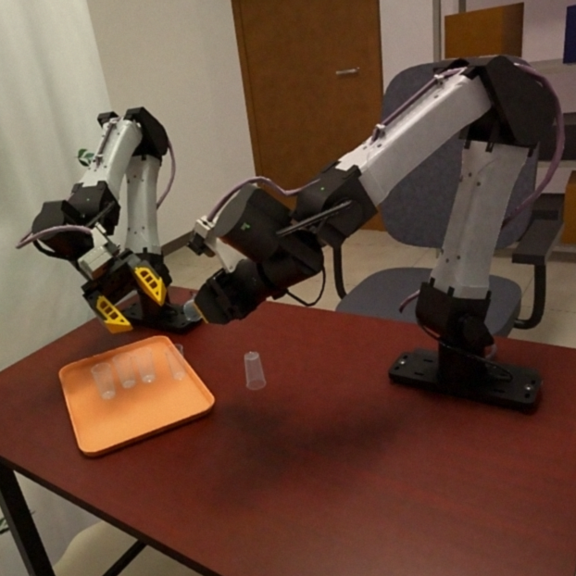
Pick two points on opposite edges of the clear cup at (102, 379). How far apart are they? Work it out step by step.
Real span ≈ 5.9 cm
Edges: (99, 364), (106, 399)
Span in pixels = √((106 - 99)² + (399 - 364)²) = 36 px
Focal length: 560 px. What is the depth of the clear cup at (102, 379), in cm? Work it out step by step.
Depth = focal length × real span / span in pixels = 560 × 5.9 / 36 = 91.8 cm
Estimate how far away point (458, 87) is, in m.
0.62
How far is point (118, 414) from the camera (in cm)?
89.0
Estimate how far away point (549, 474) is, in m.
0.64
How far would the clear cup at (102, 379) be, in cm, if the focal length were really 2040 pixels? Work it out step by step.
Depth = focal length × real span / span in pixels = 2040 × 5.9 / 36 = 334.3 cm
